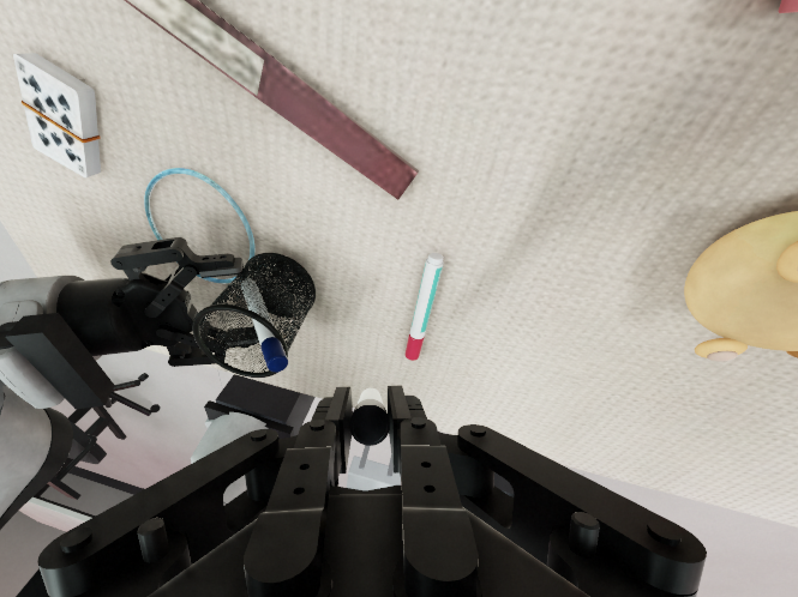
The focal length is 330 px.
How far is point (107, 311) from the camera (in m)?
0.303
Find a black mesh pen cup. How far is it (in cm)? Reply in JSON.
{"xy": [276, 281], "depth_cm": 32.1}
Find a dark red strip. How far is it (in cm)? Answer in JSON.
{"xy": [292, 94], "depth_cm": 25.3}
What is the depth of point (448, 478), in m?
0.076
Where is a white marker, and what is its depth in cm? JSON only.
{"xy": [419, 314], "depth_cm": 35.2}
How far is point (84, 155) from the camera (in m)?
0.325
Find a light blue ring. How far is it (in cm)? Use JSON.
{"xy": [223, 193], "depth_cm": 32.9}
